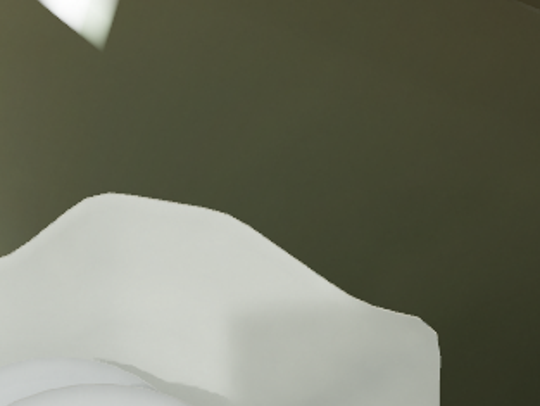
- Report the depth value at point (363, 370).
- About 149 millimetres.
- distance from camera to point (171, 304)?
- About 151 millimetres.
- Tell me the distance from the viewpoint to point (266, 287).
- About 145 millimetres.
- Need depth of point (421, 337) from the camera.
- About 142 millimetres.
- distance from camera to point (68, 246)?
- About 140 millimetres.
